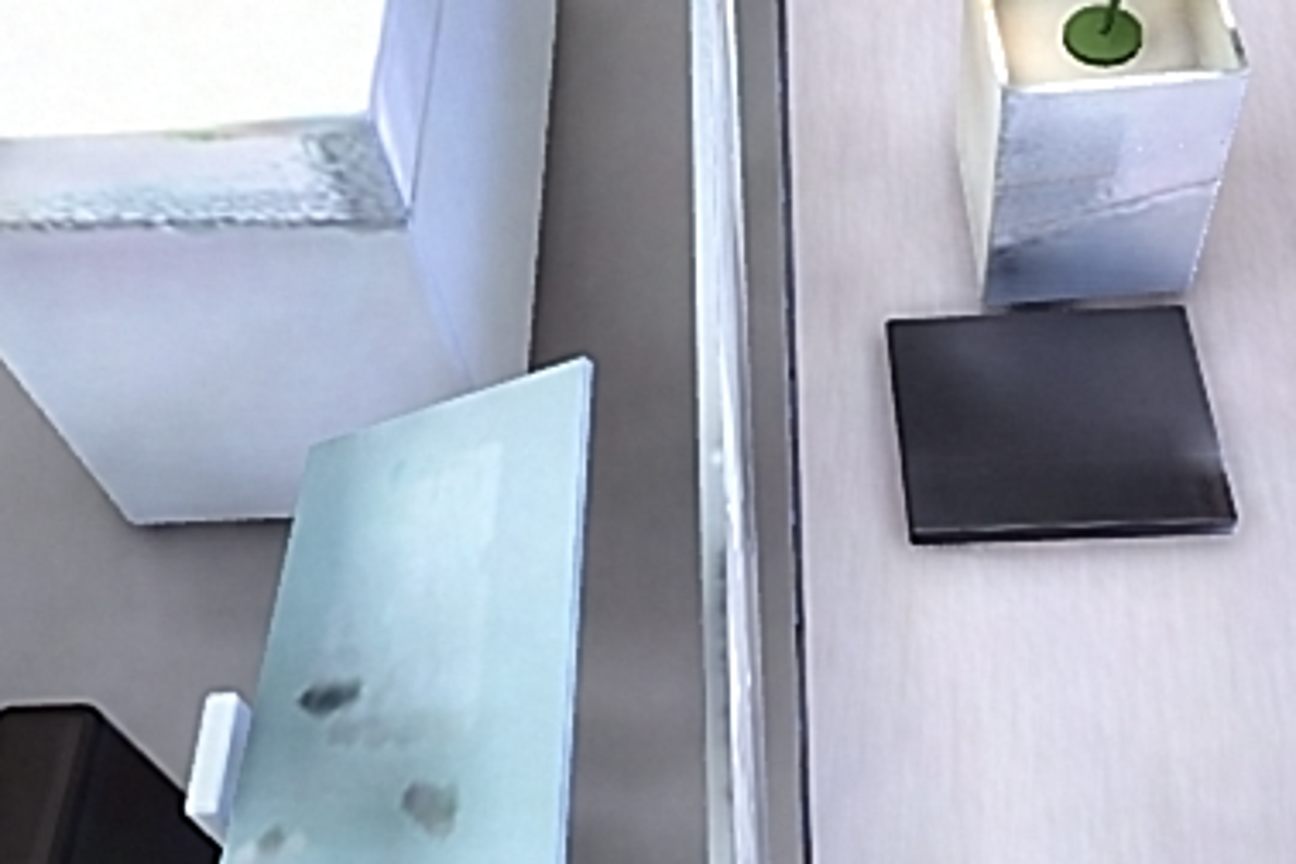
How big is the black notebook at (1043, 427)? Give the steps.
Actual span ≈ 11.2 cm
Edge pixels: (898, 434), (1213, 419)
Apparent span = √((1213 − 898)² + (434 − 419)²) = 315 px
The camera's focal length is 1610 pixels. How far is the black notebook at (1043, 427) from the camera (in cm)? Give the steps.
Depth = focal length × actual span / apparent span = 1610 × 11.2 / 315 = 57.2 cm
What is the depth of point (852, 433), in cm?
60.0
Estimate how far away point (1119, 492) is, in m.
0.56
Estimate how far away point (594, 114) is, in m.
0.71
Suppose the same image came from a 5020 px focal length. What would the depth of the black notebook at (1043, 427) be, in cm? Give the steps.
Depth = focal length × actual span / apparent span = 5020 × 11.2 / 315 = 178.5 cm
